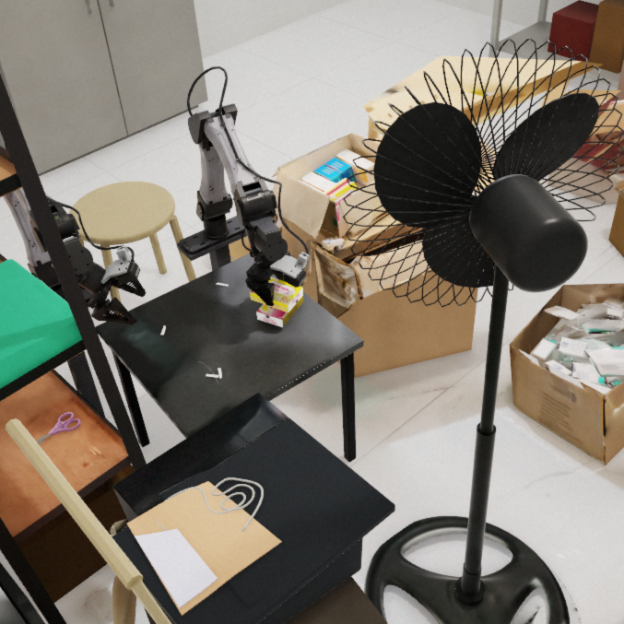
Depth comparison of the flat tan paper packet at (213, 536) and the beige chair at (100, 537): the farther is the flat tan paper packet.
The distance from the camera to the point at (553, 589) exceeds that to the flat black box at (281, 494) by 0.39 m.
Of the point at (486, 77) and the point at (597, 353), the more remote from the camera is the point at (486, 77).
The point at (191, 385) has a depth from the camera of 1.76 m.
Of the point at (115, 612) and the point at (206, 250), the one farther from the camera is the point at (206, 250).
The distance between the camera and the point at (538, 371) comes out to 2.06 m.
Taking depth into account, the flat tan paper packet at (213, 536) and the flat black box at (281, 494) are 0.14 m apart.
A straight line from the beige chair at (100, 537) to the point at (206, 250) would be 1.18 m long.
